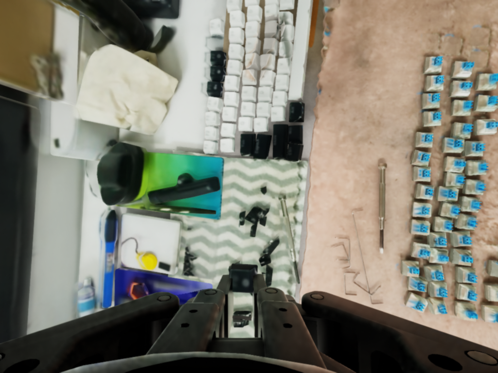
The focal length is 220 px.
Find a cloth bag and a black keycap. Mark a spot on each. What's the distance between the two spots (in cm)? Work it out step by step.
Cloth bag: pixel (126, 86), depth: about 24.1 cm
Black keycap: pixel (239, 273), depth: about 13.2 cm
Offset across the image: about 20.3 cm
Depth offset = 24.1 - 13.2 = 10.9 cm
Straight-line distance = sqrt(offset across the image^2 + depth offset^2) = sqrt(20.3^2 + 10.9^2) = 23.0 cm
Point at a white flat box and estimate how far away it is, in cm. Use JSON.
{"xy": [162, 239], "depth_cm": 26.7}
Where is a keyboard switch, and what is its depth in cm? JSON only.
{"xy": [426, 99], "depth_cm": 21.8}
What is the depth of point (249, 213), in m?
0.250
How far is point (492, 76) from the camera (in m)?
0.206
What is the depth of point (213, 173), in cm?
26.1
